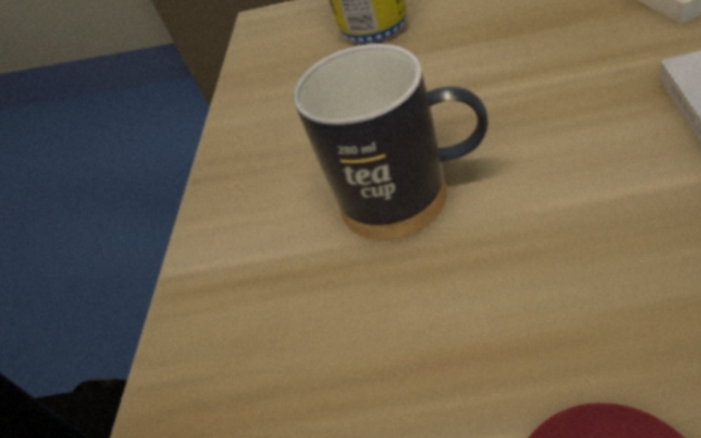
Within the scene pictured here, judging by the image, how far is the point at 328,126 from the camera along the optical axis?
13.20 inches

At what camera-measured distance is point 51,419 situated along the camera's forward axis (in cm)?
60.5

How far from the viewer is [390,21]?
21.83 inches

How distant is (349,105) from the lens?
40.5cm

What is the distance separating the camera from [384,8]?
1.783ft

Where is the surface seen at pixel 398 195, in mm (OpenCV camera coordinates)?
(31, -15, 370)

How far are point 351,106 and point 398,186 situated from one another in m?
0.075

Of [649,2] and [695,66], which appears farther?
[649,2]

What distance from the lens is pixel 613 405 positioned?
11.17 inches

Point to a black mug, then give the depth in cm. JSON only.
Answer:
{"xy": [359, 153], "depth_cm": 34.4}

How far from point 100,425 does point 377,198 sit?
2.499 ft

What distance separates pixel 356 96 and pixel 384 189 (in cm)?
7.6

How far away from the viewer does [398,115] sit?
0.332m

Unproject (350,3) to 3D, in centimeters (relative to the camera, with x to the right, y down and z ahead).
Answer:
(0.2, -19.4, 53.9)

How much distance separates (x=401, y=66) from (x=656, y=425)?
0.801ft

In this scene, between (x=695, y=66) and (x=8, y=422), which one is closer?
(x=695, y=66)

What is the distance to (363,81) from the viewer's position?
1.297 feet
